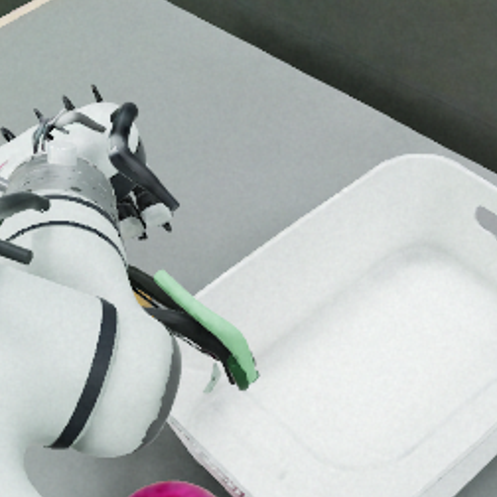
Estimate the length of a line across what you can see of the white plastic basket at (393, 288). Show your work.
Real span ≈ 21.3 cm
Edge pixels: (280, 233), (495, 455)
Apparent span = √((495 - 280)² + (455 - 233)²) = 309 px
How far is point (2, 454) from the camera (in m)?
0.25
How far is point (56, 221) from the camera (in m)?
0.34
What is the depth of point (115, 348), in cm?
28.2
